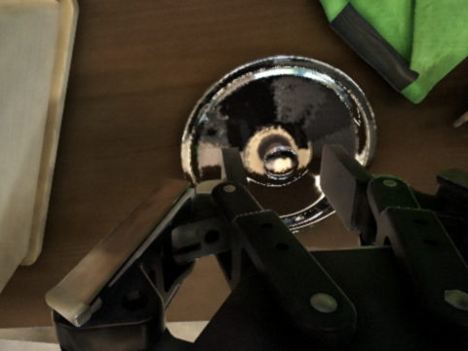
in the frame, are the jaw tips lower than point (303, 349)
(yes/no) No.
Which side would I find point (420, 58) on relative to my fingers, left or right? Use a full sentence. The lateral correction needed for point (420, 58) is to the right.
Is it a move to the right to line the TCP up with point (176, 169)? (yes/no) No
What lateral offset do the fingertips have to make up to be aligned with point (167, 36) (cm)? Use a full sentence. With respect to the gripper tips, the lateral displacement of point (167, 36) is 5.1 centimetres to the left.
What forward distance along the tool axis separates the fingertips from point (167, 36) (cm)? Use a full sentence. Measured along the approach axis, the fingertips are short of point (167, 36) by 2.4 centimetres.
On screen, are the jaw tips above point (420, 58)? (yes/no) No.
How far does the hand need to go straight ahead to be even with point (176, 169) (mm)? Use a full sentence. The remaining forward travel before the fingers are even with point (176, 169) is 24 millimetres.
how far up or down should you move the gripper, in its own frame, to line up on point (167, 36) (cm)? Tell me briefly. The gripper should go 5.2 centimetres up.
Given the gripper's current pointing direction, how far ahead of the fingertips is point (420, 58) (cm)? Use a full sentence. In the gripper's forward direction, the gap from the tips to point (420, 58) measures 1.1 centimetres.
